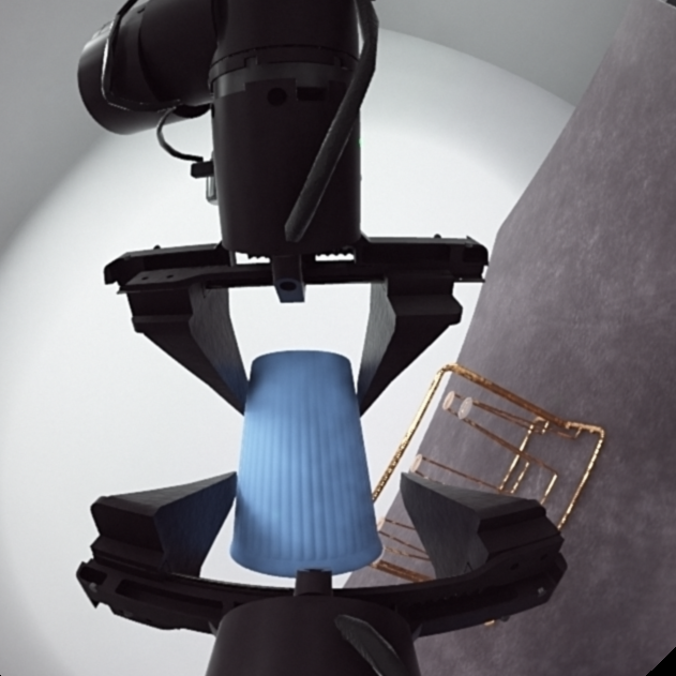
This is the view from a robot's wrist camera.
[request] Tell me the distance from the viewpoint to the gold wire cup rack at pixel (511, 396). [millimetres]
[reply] 307 millimetres
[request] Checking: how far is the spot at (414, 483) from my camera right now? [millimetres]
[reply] 146 millimetres
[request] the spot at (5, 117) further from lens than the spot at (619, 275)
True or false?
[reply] True
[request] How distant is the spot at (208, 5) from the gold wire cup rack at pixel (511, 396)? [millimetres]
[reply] 368 millimetres
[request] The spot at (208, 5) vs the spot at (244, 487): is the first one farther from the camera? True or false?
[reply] False
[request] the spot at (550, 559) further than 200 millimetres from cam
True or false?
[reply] False
